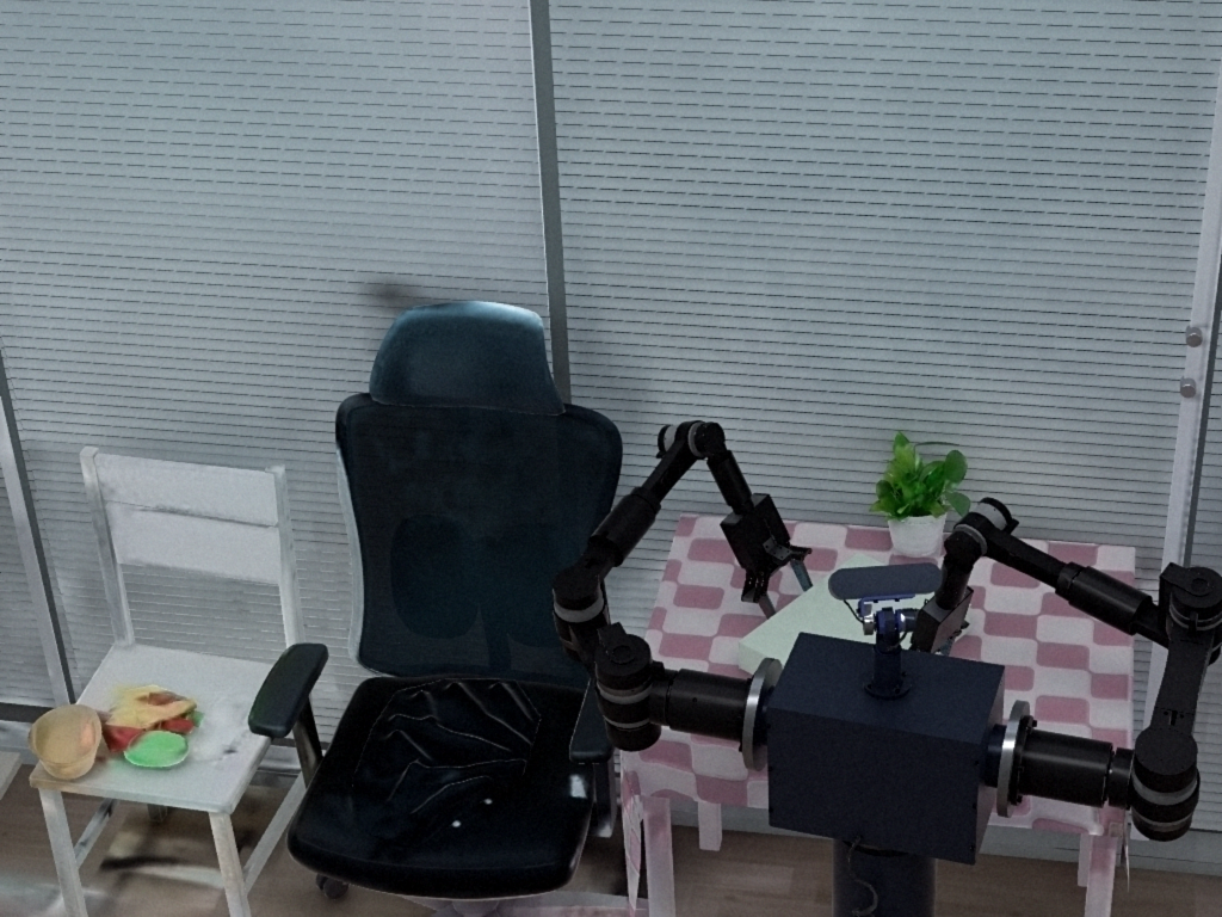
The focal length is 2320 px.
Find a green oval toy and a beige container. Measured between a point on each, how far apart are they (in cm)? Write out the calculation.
Green oval toy: at (146, 744), depth ~ 421.8 cm
Beige container: at (68, 742), depth ~ 430.9 cm
Offset in the image plane ~ 16.2 cm
Depth offset = 430.9 - 421.8 = 9.1 cm
Distance = sqrt(offset in the image plane**2 + depth offset**2) = sqrt(16.2**2 + 9.1**2) = 18.6 cm
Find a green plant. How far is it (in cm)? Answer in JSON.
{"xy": [914, 537], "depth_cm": 407.7}
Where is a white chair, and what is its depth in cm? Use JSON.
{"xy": [155, 535], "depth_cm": 438.2}
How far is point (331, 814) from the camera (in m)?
4.09
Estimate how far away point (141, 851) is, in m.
4.72
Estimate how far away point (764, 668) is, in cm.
336.5
